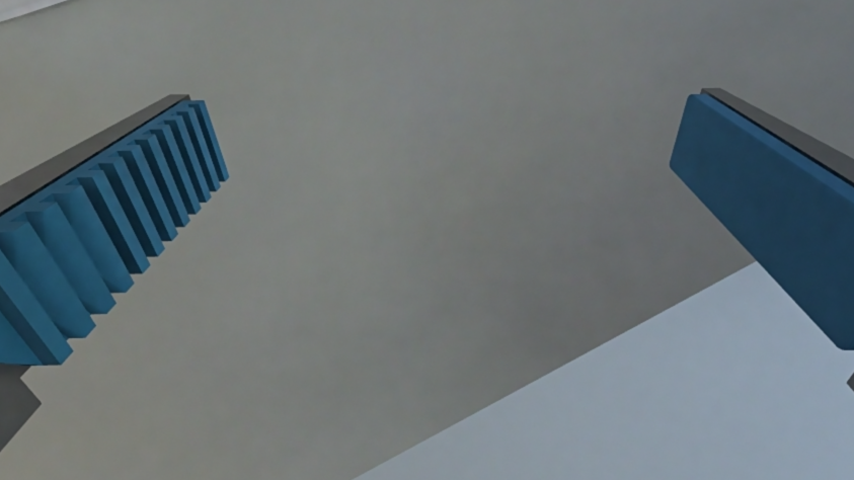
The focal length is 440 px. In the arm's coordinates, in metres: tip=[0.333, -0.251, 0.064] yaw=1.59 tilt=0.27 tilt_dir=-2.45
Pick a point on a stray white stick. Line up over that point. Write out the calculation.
Stray white stick: pixel (33, 1)
Where the gripper would land: (490, 90)
Gap right in the picture ≈ -0.193 m
Gap up in the picture ≈ 0.036 m
Picture right, in the arm's axes = (cos(yaw), sin(yaw)) = (cos(1.59), sin(1.59)) = (-0.019, 1.000)
Picture up, in the arm's axes = (-sin(yaw), cos(yaw)) = (-1.000, -0.019)
Move = gap right * picture right + gap up * picture up = -0.193 * (-0.019, 1.000) + 0.036 * (-1.000, -0.019) = (-0.032, -0.194) m
Target = tip + move = (0.333, -0.251) + (-0.032, -0.194) = (0.301, -0.445) m
Distance to move = sqrt((-0.032)^2 + (-0.194)^2) = 0.197 m
Already lined up (within 0.02 m)? 0.197 >= 0.02, so no
